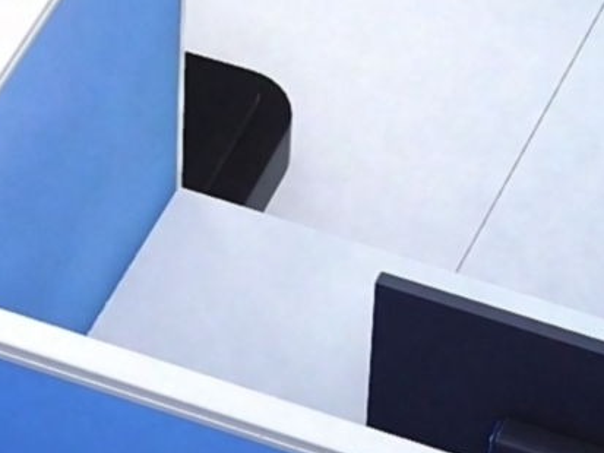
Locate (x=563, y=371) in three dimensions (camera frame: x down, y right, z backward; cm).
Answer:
(10.9, 19.7, -379.8)

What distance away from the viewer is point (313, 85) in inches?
222.91

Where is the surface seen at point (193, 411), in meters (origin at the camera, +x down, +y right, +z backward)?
(0.135, -0.079, -3.681)

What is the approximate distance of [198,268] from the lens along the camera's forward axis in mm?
4410

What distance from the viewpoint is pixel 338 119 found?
5624 mm

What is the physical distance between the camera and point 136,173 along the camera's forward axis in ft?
14.27

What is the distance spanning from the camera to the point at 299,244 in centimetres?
443.5

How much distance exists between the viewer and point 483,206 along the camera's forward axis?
553.3 centimetres

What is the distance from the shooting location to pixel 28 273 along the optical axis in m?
4.14

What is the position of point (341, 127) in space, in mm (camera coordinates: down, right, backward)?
(-110, 44, -5614)

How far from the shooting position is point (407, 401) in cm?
388.8

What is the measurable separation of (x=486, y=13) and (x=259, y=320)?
1.45 metres

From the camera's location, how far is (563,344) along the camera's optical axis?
377.8 cm

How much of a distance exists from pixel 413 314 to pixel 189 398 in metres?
0.23

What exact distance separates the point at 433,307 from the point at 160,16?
1.875 feet
